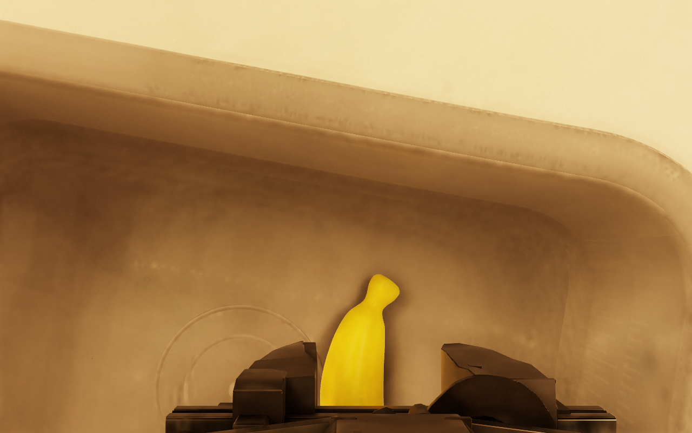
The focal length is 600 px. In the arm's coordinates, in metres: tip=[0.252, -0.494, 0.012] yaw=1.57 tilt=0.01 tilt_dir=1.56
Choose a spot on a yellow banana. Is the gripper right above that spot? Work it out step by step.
Yellow banana: at (351, 346)
Where the gripper would land: (374, 374)
Offset right in the picture ~ -0.008 m
Offset up in the picture ~ 0.010 m
Picture right, in the arm's axes = (cos(yaw), sin(yaw)) = (cos(1.57), sin(1.57)) = (0.001, 1.000)
Picture up, in the arm's axes = (-sin(yaw), cos(yaw)) = (-1.000, 0.001)
Move = offset right * picture right + offset up * picture up = -0.008 * (0.001, 1.000) + 0.010 * (-1.000, 0.001) = (-0.010, -0.008) m
Goal = tip + move = (0.252, -0.494) + (-0.010, -0.008) = (0.242, -0.502) m
Distance to move = sqrt((-0.010)**2 + (-0.008)**2) = 0.013 m
Lined up (within 0.02 m)? 0.013 < 0.02, so yes
